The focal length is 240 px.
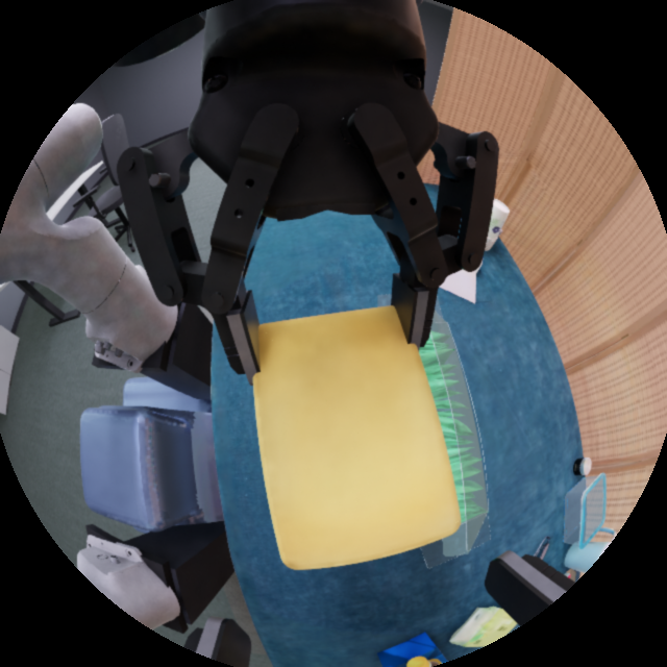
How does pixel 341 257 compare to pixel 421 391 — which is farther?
pixel 341 257

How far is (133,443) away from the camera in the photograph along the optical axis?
246mm

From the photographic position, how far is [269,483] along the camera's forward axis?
0.07 metres

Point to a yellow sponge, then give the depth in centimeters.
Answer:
[313,381], 9.3 centimeters

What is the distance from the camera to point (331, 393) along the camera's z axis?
91 millimetres

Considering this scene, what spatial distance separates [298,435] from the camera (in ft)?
0.27

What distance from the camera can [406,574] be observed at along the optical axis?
0.21 metres

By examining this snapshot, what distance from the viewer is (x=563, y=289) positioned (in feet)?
2.43

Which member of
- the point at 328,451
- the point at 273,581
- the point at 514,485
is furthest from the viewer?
the point at 514,485

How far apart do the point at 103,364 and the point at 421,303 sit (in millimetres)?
521

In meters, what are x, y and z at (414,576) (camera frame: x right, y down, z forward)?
(0.119, 0.358, 0.206)

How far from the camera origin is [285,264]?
429mm

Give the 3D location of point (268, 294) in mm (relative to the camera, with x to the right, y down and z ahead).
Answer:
(-112, -67, 398)

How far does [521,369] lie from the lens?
1.165 ft

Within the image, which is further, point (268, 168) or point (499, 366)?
point (499, 366)

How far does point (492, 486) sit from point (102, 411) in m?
0.67

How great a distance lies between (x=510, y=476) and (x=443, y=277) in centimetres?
40.7

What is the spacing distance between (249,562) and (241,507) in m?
0.09
